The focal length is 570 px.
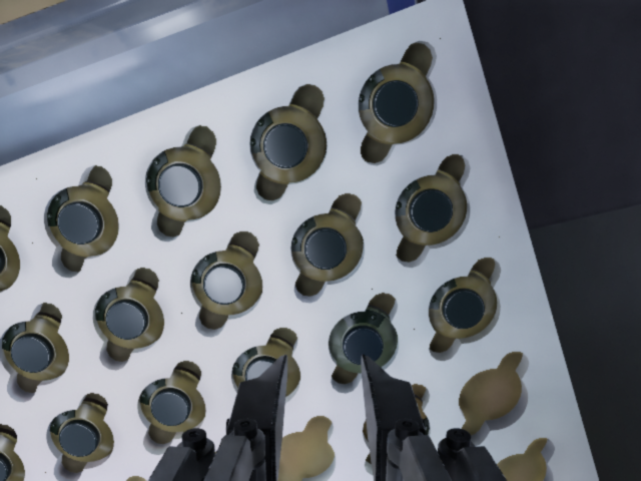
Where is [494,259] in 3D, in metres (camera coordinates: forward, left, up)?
(0.248, -0.076, -0.008)

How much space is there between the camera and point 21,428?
10.30 inches

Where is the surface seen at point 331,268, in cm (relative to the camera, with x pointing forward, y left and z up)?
(24.0, -0.4, -1.2)

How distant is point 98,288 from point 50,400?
61 mm

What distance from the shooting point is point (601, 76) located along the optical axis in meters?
0.560

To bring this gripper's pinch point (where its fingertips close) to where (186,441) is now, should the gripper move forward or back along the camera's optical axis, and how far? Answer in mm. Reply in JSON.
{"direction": "back", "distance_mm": 74}

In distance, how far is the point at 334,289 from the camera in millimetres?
244

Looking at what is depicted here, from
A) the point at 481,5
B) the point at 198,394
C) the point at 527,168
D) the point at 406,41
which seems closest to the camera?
the point at 406,41

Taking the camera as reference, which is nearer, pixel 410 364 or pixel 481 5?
pixel 410 364

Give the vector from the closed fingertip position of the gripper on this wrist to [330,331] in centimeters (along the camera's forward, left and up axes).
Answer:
(3.3, -0.3, 0.6)

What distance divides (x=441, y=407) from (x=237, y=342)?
3.83 inches

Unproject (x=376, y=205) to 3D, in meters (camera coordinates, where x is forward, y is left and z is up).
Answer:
(0.235, -0.023, 0.014)

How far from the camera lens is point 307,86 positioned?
0.231 m

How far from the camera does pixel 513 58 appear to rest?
0.556 meters

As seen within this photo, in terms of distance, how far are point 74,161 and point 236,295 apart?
8.6 centimetres

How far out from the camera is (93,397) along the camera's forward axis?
0.267 metres

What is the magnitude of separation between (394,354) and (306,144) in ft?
0.335

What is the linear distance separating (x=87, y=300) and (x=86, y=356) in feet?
0.088

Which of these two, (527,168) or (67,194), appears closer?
(67,194)

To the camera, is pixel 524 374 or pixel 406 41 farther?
pixel 524 374

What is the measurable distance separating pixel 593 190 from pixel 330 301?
45.1cm

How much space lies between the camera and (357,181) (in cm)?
23.3

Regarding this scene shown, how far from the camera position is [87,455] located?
263 millimetres

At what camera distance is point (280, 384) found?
0.586 feet

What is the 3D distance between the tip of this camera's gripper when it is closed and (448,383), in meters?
0.071

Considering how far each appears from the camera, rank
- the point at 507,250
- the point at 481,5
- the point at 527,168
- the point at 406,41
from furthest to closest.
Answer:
the point at 527,168 > the point at 481,5 > the point at 507,250 > the point at 406,41

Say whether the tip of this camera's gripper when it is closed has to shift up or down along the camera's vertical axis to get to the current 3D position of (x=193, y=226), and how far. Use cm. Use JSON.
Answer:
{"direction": "up", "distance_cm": 5.2}
